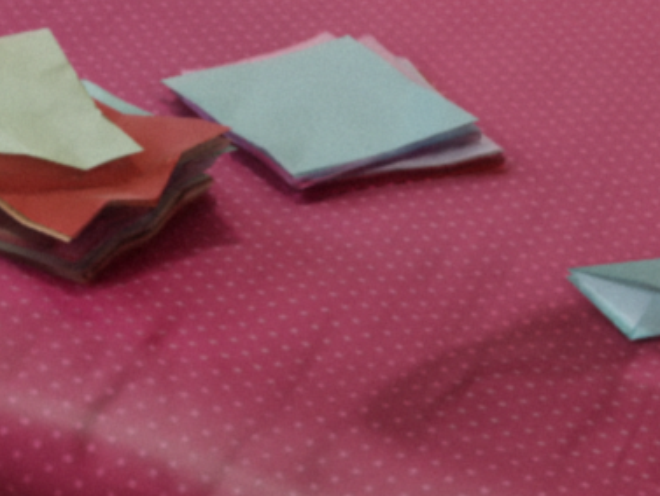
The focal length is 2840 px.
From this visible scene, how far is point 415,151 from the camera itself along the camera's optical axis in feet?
5.613

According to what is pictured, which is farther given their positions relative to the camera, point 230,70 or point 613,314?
point 230,70

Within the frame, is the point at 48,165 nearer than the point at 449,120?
Yes

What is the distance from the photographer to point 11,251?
5.082ft

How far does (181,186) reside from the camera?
1627mm

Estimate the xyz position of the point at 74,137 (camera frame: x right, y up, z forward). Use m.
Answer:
(-0.143, 0.062, 1.592)

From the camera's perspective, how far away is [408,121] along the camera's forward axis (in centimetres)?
173.1

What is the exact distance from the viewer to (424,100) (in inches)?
69.20

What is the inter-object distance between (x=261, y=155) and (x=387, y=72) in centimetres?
13.7

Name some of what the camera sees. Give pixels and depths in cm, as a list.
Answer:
- pale green paper sheet (16,77): 163.4 cm
- light blue paper sheet (298,125): 171.7 cm

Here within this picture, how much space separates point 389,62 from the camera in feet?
5.947

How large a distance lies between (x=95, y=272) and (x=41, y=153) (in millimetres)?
72

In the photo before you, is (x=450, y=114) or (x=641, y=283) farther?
(x=450, y=114)

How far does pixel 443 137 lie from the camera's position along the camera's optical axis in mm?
1726

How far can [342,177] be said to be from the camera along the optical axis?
5.526 ft

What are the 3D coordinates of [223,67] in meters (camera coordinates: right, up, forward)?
(-0.067, 0.113, 1.778)

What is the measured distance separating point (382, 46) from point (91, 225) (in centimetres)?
34.5

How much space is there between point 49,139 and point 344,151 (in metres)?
0.195
